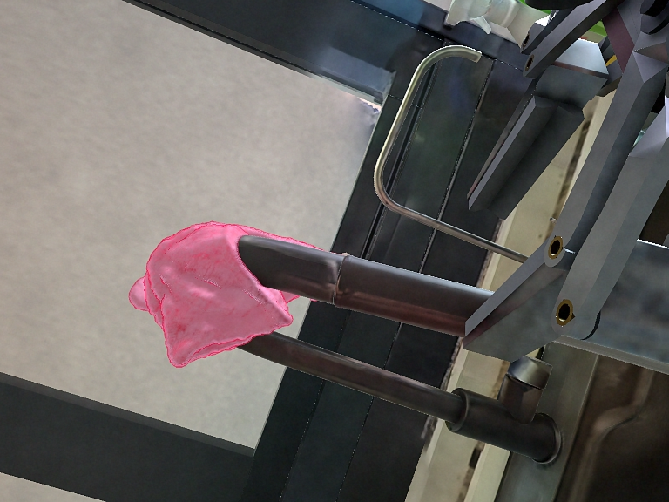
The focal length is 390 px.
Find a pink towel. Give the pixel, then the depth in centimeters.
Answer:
[180,300], 22.6 centimeters

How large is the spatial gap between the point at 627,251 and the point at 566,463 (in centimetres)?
40.9

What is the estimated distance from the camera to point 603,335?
0.082 meters

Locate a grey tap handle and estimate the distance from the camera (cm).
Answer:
[538,368], 39.8 cm

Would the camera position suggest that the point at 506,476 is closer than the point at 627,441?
No

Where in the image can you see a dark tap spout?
[450, 303]

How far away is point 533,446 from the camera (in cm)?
39.6

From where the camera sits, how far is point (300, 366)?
38.2 cm

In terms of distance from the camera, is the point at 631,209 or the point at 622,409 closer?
the point at 631,209

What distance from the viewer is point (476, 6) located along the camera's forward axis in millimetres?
446

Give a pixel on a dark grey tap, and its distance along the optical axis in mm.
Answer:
[523, 425], 397 mm

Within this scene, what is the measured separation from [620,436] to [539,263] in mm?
394

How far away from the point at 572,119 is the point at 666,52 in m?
0.077

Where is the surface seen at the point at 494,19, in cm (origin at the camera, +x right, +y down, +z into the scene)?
(19.0, -27.5, 46.6)

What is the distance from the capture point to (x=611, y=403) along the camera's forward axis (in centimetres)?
39.0

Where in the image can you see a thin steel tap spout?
(422,218)

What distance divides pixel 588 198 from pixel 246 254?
0.543ft

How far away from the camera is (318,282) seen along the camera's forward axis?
0.209 m

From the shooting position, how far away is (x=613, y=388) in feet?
1.283

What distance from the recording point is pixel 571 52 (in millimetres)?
149

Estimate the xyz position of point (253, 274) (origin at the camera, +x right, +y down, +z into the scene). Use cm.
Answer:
(-4.5, 1.3, 21.6)

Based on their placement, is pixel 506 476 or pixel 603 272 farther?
pixel 506 476
